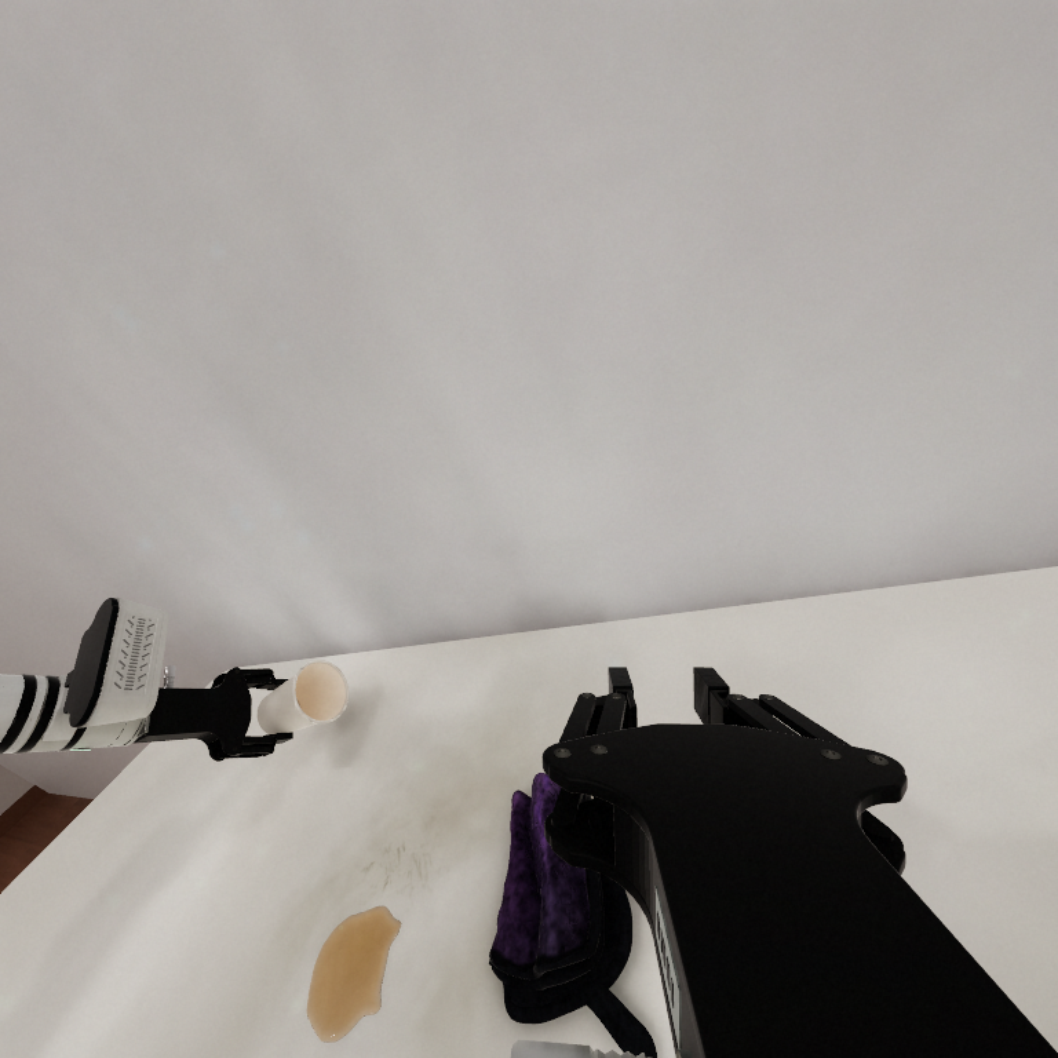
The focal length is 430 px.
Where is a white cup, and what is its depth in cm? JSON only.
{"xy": [324, 692], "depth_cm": 53.3}
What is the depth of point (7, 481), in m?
0.684
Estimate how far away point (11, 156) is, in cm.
38.5
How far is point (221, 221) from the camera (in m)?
0.370
